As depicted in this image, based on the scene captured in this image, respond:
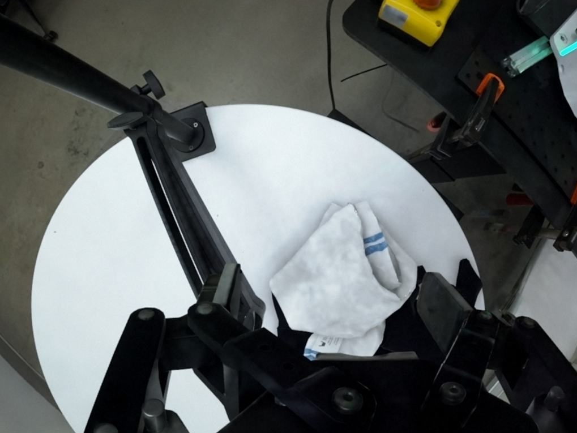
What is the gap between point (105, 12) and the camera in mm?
1212

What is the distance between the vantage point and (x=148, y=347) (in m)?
0.087

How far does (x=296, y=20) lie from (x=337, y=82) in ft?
0.963

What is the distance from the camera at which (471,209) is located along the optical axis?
124.4cm

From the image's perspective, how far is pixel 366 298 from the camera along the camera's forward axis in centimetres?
47.5

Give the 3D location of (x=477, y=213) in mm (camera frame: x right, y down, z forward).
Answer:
(646, -15, 1093)

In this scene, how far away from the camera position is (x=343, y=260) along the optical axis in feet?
1.600

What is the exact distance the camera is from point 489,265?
1.257 metres

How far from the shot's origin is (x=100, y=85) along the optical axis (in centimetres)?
24.6

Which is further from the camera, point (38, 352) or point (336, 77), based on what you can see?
point (336, 77)

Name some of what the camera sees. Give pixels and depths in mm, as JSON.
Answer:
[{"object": "yellow emergency stop box", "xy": [427, 24], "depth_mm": 337}, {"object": "white cloth", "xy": [357, 264], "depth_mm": 475}]

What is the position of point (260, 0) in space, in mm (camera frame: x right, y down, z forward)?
(-94, -844, 1203)

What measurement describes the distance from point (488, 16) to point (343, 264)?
415 mm

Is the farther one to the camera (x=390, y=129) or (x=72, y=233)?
(x=390, y=129)

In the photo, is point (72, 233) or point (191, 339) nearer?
point (191, 339)

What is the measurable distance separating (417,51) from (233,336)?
42.5cm

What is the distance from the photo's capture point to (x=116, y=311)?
0.566 meters

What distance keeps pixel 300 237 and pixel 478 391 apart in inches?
19.07
